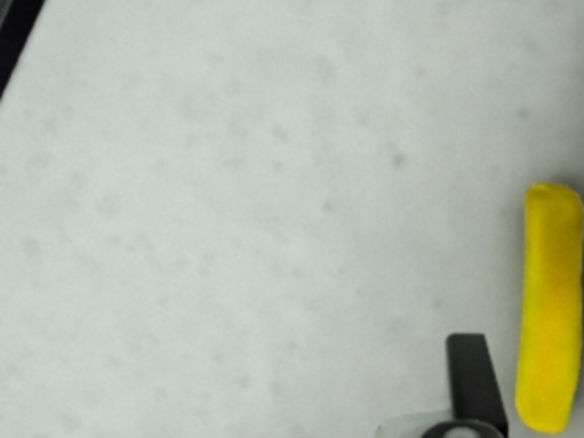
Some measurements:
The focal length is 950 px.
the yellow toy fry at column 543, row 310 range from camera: 0.199 m
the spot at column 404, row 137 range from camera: 0.199 m
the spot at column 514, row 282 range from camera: 0.205 m
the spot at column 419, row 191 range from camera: 0.202 m
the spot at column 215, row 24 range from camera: 0.198 m
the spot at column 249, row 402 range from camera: 0.219 m
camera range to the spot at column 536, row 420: 0.204 m
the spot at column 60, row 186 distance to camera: 0.210 m
